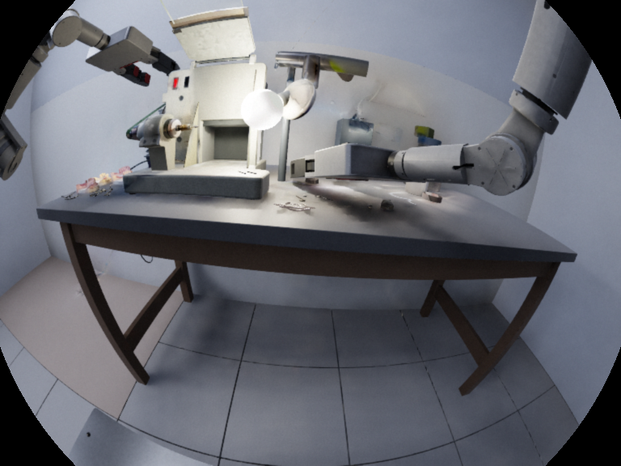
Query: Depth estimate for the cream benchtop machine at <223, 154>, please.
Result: 0.587 metres.
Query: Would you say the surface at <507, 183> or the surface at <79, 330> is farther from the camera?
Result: The surface at <79, 330> is the more distant one.
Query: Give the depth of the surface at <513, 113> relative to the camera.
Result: Approximately 0.150 metres.
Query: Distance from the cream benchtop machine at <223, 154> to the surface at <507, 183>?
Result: My estimate is 0.637 metres.
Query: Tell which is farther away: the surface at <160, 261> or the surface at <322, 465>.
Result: My answer is the surface at <160, 261>.
